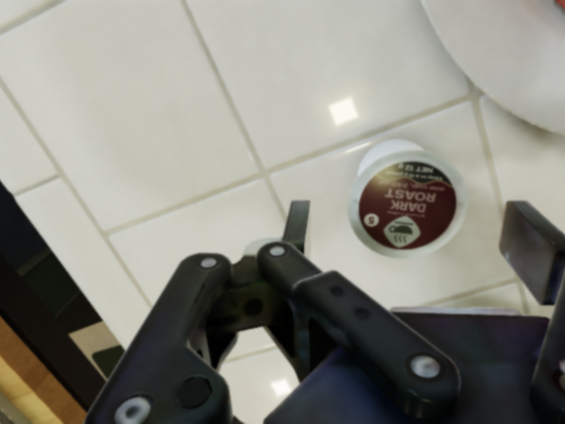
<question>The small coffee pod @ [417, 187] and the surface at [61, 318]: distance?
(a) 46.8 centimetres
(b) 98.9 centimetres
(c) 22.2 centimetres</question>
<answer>(b) 98.9 centimetres</answer>
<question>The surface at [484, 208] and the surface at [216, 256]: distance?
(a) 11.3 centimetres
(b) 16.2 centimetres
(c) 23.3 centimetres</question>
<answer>(b) 16.2 centimetres</answer>
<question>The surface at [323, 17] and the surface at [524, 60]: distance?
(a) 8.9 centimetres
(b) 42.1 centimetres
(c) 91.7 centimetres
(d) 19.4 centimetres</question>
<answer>(a) 8.9 centimetres</answer>
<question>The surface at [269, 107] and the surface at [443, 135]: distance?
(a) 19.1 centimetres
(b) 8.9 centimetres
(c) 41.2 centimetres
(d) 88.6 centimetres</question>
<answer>(b) 8.9 centimetres</answer>
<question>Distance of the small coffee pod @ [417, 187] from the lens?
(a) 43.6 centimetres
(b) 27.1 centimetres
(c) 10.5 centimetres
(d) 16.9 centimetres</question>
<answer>(d) 16.9 centimetres</answer>
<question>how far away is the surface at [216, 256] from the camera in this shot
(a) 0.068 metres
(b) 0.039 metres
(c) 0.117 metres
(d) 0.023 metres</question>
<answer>(c) 0.117 metres</answer>
